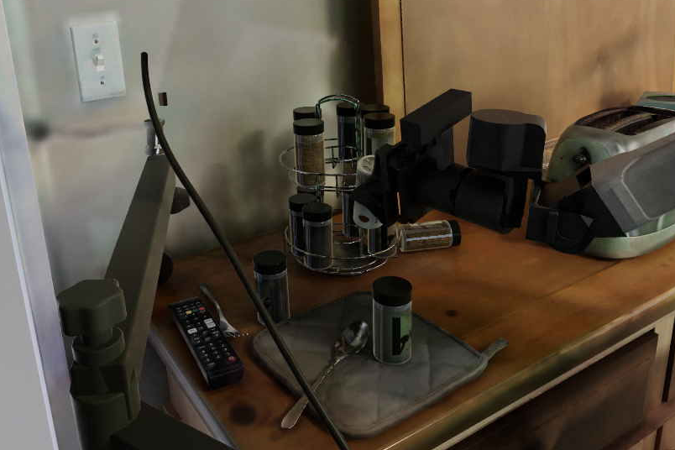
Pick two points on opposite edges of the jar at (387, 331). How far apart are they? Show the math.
Physical size: about 4.1 cm
Edge pixels: (373, 331), (411, 331)
Size in pixels = 411 - 373 = 38 px
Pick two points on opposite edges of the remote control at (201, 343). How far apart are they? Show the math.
Physical size: about 4.4 cm
Edge pixels: (190, 350), (222, 332)
Size in pixels = sqrt((222 - 190)^2 + (350 - 332)^2) = 37 px
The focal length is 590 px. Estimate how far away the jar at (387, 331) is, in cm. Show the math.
Depth = focal length * physical size / size in pixels = 590 * 4.1 / 38 = 63.7 cm
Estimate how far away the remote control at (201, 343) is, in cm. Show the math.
Depth = focal length * physical size / size in pixels = 590 * 4.4 / 37 = 70.2 cm
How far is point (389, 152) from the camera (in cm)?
64.8
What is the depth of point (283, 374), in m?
0.667
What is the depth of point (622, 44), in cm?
128.3
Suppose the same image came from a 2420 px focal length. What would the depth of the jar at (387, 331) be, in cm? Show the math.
Depth = focal length * physical size / size in pixels = 2420 * 4.1 / 38 = 261.1 cm
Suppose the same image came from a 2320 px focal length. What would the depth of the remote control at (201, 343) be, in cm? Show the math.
Depth = focal length * physical size / size in pixels = 2320 * 4.4 / 37 = 275.9 cm
